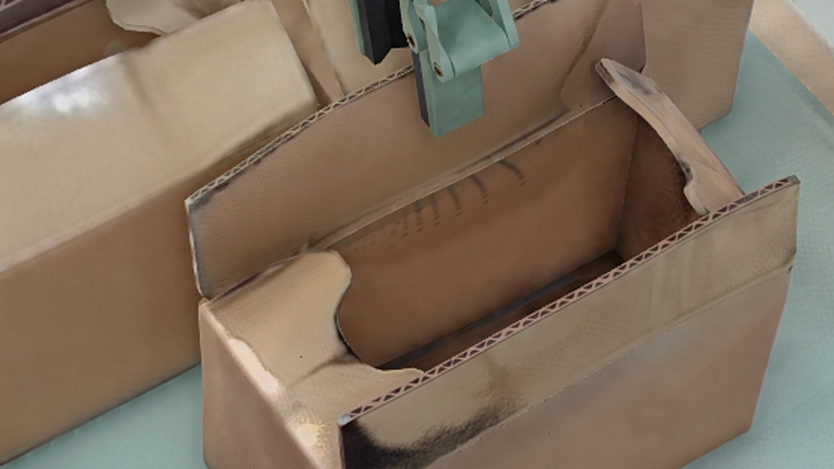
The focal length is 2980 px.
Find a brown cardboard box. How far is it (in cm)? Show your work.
Pixel: (535, 400)
Edge pixels: (203, 452), (725, 165)
Size in pixels = √((725 − 203)² + (452 − 165)²) = 596 px
Real size ≈ 25.6 cm
Depth = focal length × real size / size in pixels = 2980 × 25.6 / 596 = 128.0 cm
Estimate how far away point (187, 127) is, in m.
1.21
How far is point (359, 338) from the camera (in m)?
1.30
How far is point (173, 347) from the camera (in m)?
1.30
